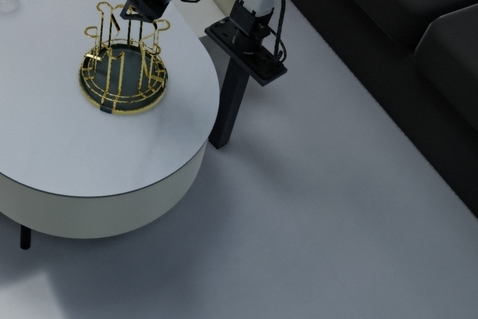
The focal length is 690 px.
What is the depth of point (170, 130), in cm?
148.6
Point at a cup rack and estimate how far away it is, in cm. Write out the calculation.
Pixel: (138, 81)
Edges: (85, 54), (164, 65)
Apparent size = √((164 − 85)² + (65 − 54)²) = 80 px
True size ≈ 18.4 cm
Distance from the camera = focal length × true size / apparent size = 690 × 18.4 / 80 = 158.7 cm
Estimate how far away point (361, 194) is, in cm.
188.3
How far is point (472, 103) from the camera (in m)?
1.707
